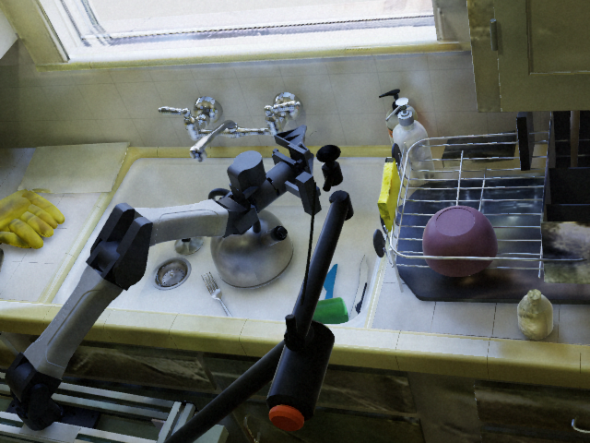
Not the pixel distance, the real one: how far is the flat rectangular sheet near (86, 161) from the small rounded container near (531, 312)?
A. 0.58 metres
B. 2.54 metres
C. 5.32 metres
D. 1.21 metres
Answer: D
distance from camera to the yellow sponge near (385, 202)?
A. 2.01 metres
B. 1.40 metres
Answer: B
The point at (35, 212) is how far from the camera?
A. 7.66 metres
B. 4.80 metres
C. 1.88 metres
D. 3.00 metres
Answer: C
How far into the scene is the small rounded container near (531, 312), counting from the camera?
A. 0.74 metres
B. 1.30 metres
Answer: B
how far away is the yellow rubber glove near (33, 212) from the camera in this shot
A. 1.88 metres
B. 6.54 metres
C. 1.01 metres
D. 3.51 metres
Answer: A
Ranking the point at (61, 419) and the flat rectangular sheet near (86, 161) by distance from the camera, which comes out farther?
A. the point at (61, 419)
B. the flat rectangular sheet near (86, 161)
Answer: B
